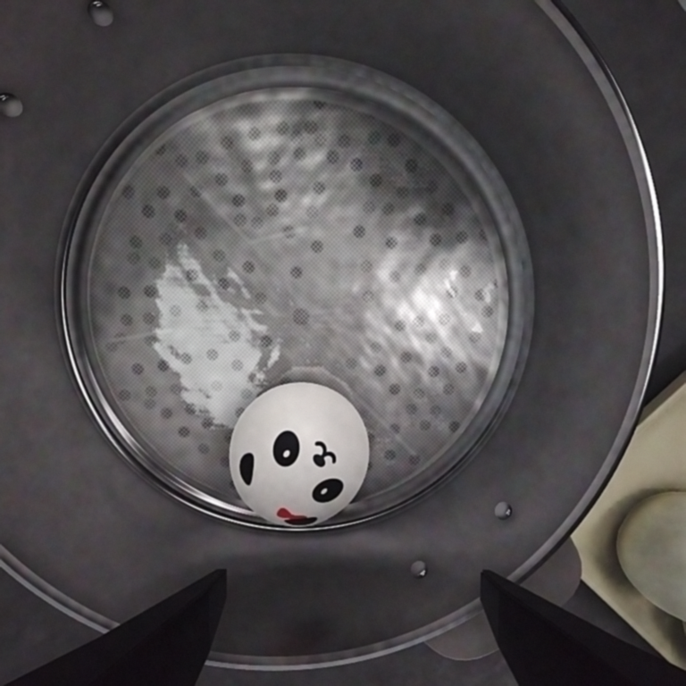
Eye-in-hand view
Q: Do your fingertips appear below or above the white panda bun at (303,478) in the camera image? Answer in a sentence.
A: In the camera image, the fingertips are below the white panda bun at (303,478).
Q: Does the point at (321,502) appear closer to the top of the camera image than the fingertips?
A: Yes.
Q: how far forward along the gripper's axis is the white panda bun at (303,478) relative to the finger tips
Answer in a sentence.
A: It's 3.6 centimeters.
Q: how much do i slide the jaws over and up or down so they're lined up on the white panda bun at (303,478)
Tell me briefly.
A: About 2.0 centimeters to the left and 1.3 centimeters up.
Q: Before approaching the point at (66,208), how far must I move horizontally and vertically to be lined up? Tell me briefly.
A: Just 13.2 centimeters to the left and 13.1 centimeters up.
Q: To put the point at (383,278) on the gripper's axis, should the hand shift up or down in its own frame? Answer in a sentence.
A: In the tool frame, pointing straight at the point at (383,278) requires the gripper to move up.
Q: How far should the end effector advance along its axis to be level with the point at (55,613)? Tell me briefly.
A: 9.7 centimeters along the approach axis.
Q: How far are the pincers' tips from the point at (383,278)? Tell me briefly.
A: Around 12.9 centimeters, I'd say.
